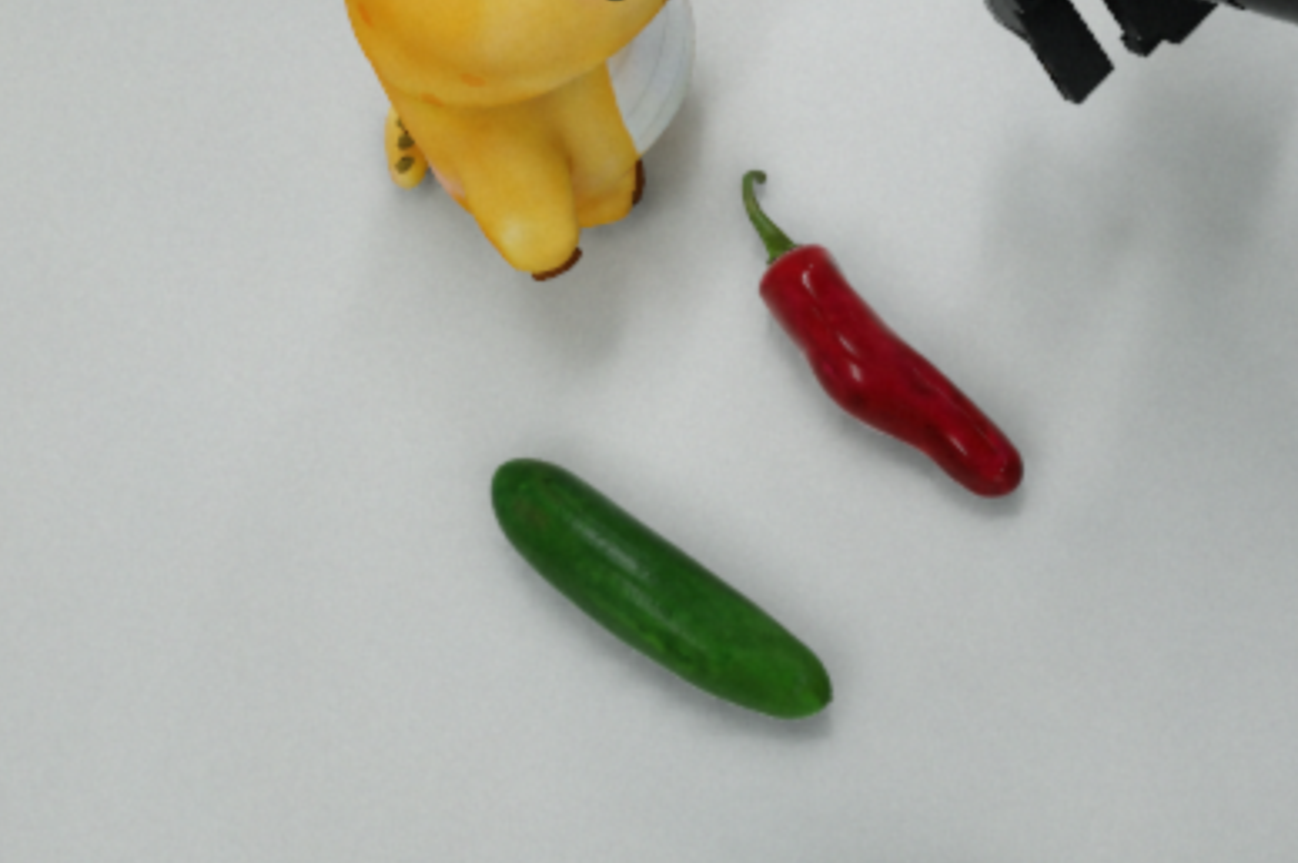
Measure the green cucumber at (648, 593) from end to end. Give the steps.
Physical size ≈ 16.5 cm
Edges: (491, 479), (815, 715)
Size in pixels = √((815 - 491)² + (715 - 479)²) = 401 px
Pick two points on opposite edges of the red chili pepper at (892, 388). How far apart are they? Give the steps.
Physical size ≈ 13.9 cm
Edges: (766, 251), (992, 497)
Size in pixels = √((992 - 766)² + (497 - 251)²) = 334 px
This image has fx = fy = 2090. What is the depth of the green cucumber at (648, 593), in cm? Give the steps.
Distance from the camera = focal length · physical size / size in pixels = 2090 · 16.5 / 401 = 86.0 cm
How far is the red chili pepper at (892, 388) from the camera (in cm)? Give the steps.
Distance from the camera = focal length · physical size / size in pixels = 2090 · 13.9 / 334 = 87.0 cm
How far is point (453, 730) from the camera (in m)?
0.899
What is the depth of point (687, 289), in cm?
92.4
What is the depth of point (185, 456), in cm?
94.5
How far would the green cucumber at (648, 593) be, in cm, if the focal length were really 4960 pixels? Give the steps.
Distance from the camera = focal length · physical size / size in pixels = 4960 · 16.5 / 401 = 204.1 cm
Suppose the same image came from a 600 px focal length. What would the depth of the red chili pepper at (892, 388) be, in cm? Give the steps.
Distance from the camera = focal length · physical size / size in pixels = 600 · 13.9 / 334 = 25.0 cm
